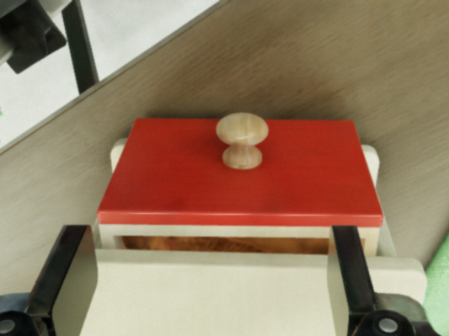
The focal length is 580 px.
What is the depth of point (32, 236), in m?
0.360
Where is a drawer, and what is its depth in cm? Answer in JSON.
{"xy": [157, 195], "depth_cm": 24.1}
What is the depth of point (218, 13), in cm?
28.8
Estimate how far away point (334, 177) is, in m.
0.255
